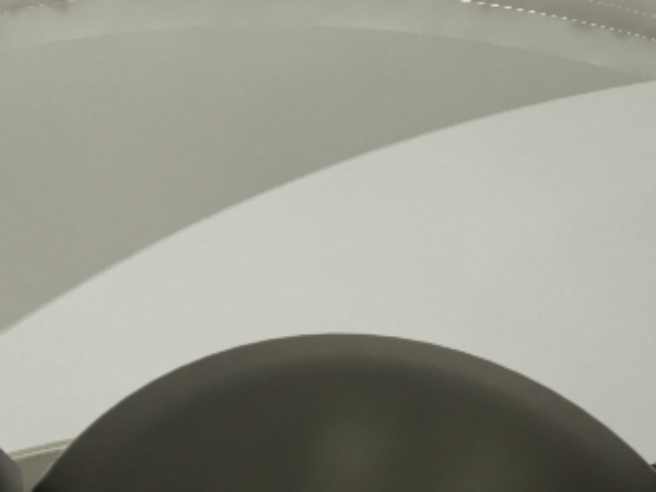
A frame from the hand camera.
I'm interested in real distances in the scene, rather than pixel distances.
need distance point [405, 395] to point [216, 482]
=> 13 millimetres.
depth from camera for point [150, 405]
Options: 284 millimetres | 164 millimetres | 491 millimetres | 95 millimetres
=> 95 millimetres
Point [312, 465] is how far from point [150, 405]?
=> 12 millimetres.
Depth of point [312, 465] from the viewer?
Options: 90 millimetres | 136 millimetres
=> 90 millimetres
